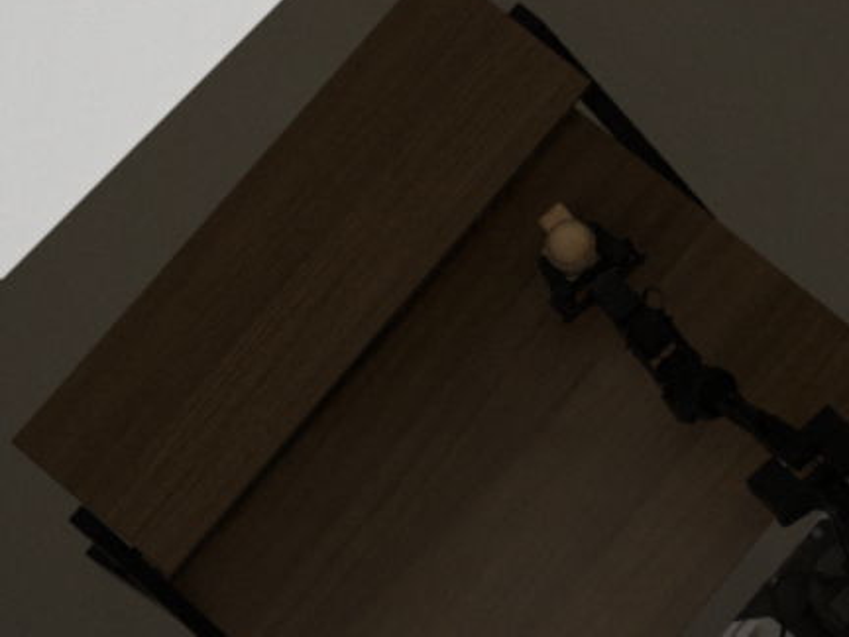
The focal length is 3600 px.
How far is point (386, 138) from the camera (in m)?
3.51
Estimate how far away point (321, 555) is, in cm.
353.9
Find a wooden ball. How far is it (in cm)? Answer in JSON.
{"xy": [576, 240], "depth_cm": 342.6}
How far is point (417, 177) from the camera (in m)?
3.50
